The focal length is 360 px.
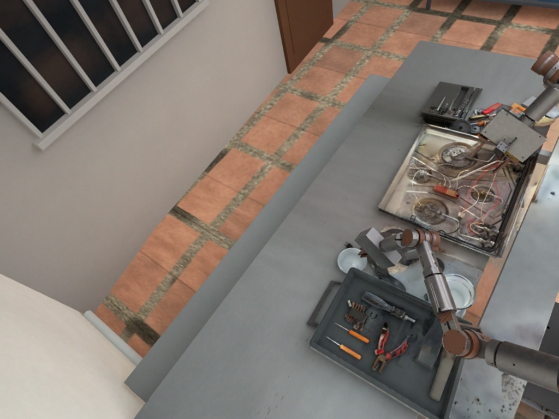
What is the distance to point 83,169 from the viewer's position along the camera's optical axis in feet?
6.864

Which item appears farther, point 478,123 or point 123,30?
point 123,30

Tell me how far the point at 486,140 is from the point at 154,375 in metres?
1.603

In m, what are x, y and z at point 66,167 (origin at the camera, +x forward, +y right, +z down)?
(2.000, -1.200, -0.238)

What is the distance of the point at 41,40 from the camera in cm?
166.6

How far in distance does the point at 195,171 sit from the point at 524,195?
7.469 feet

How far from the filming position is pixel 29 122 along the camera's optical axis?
67.87 inches

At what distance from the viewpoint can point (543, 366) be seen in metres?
0.769

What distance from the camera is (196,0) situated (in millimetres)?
2299

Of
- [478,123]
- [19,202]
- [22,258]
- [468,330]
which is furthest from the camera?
[22,258]

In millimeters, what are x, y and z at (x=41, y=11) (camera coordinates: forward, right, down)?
(1624, -1086, -904)

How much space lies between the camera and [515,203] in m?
1.387

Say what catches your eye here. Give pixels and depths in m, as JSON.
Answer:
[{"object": "dark grey tool case", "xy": [452, 97], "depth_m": 1.745}, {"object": "screwdriver", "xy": [397, 312], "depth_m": 1.187}, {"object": "beige-brown bar", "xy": [439, 384], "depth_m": 1.056}]

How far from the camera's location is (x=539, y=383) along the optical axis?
778 millimetres

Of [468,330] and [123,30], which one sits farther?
[123,30]

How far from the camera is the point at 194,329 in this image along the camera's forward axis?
1679 mm

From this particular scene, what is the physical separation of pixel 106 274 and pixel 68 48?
1492 mm

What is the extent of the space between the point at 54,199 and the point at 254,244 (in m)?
1.176
